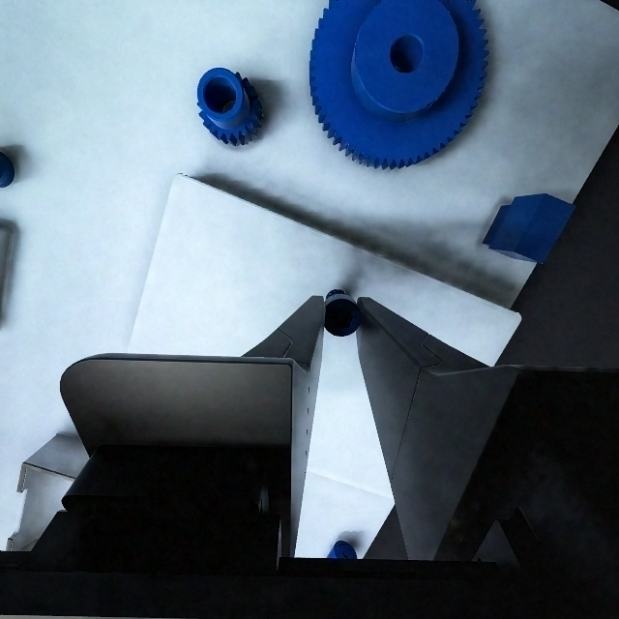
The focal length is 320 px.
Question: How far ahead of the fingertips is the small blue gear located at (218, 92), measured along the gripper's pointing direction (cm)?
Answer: 3.6cm.

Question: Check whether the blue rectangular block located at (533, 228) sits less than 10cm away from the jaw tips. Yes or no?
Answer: Yes.

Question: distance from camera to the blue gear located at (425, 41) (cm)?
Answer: 10.0cm.

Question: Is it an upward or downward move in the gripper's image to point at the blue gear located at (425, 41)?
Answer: Up.

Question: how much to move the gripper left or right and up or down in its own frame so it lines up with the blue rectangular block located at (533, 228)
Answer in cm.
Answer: Right by 6.8cm, up by 2.7cm.

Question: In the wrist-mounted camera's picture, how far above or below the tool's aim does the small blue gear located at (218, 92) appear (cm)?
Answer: Up by 6.8cm.

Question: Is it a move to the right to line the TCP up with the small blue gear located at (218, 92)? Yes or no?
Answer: No.

